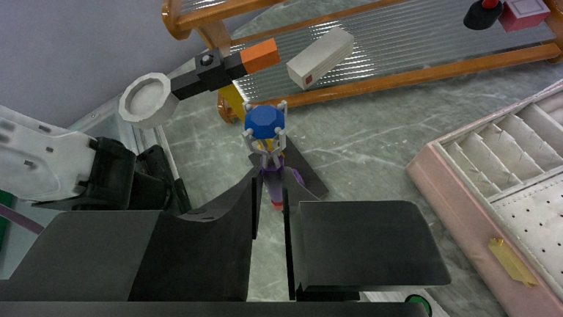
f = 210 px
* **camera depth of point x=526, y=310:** 18.4 centimetres
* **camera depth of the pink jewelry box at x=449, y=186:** 21.0 centimetres
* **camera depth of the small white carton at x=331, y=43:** 32.2 centimetres
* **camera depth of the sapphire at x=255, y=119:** 9.1 centimetres
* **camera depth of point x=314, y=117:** 34.8 centimetres
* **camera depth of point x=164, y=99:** 16.6 centimetres
